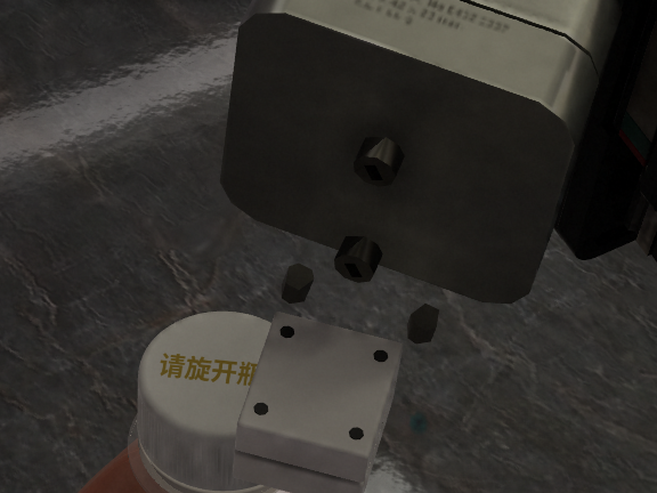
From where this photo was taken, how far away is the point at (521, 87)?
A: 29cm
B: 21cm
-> A
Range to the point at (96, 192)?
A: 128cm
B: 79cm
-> B
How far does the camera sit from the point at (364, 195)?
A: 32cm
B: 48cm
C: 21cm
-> A
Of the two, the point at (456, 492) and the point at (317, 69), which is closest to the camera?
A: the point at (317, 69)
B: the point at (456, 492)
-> A
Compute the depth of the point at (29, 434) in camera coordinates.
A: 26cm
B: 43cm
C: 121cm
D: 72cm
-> D
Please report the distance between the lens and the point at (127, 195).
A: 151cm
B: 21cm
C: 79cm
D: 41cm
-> C
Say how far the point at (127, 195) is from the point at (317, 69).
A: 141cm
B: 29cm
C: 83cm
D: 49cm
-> D
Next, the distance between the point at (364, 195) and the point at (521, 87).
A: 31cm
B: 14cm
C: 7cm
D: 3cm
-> D
